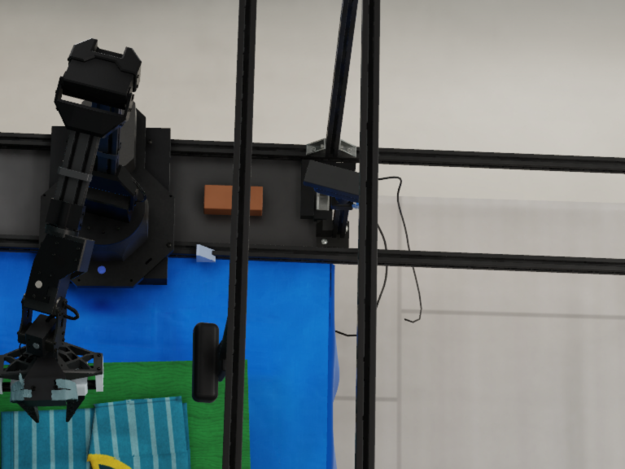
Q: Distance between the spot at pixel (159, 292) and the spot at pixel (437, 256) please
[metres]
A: 0.43 meters
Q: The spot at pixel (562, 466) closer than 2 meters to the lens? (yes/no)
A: no
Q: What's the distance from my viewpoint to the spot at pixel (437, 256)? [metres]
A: 3.65 meters
